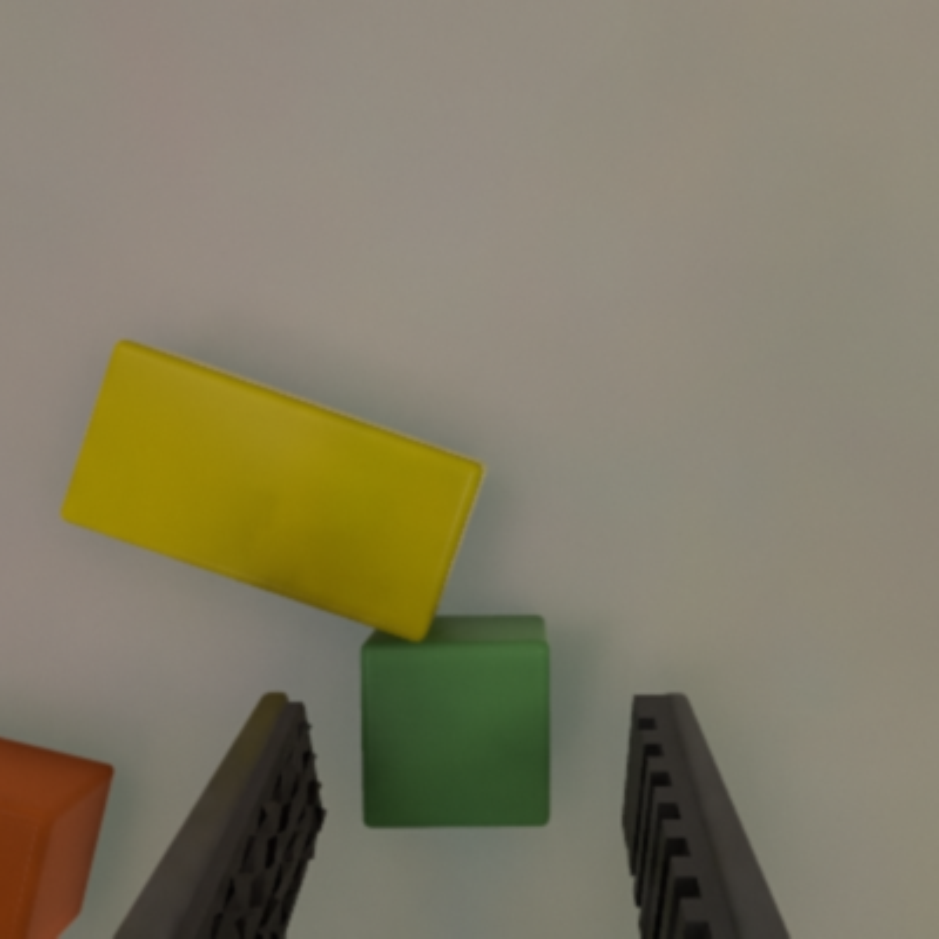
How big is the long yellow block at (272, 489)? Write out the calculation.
Real size ≈ 5.8 cm
Opposite edges: (87, 425), (457, 553)
Size in the image = √((457 − 87)² + (553 − 425)²) = 392 px
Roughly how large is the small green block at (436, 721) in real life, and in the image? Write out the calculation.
Real size ≈ 2.8 cm
Opposite edges: (361, 721), (548, 721)
Size in the image = 548 − 361 = 187 px
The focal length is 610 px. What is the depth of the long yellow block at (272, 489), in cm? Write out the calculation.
Depth = focal length × real size / size in the image = 610 × 5.8 / 392 = 9.0 cm
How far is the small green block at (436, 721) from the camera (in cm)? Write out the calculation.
Depth = focal length × real size / size in the image = 610 × 2.8 / 187 = 9.1 cm
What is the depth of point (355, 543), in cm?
9.1
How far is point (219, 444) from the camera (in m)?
0.09
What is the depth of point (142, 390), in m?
0.09
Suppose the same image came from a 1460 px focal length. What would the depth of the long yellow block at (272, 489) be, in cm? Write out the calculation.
Depth = focal length × real size / size in the image = 1460 × 5.8 / 392 = 21.6 cm
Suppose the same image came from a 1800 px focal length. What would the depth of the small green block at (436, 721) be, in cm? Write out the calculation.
Depth = focal length × real size / size in the image = 1800 × 2.8 / 187 = 27.0 cm
